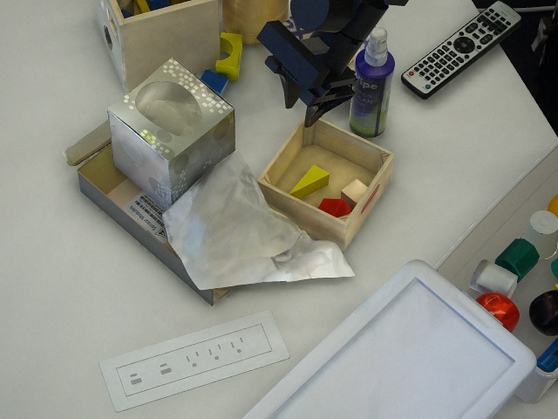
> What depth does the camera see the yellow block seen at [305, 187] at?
About 2.12 metres.
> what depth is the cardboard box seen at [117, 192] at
That's 2.08 metres.
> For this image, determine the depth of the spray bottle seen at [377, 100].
Looks like 2.13 metres.
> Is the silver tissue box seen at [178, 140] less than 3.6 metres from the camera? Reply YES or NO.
YES
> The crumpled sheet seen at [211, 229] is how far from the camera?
Depth: 2.04 metres.
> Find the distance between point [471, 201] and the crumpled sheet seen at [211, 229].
Somewhere around 0.36 metres.
